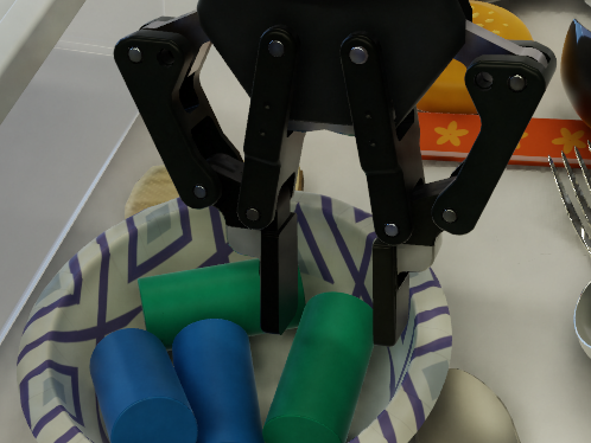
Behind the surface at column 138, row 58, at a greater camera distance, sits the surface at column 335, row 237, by 80 millimeters.
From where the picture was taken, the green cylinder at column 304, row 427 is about 446 millimeters away.
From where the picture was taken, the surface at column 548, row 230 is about 543 millimeters away.
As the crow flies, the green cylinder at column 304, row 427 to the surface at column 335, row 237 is 87 millimeters.
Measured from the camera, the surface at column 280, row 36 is 406 millimeters away.
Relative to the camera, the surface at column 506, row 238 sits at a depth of 542 millimeters.
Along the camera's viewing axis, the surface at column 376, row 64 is 400 millimeters out.
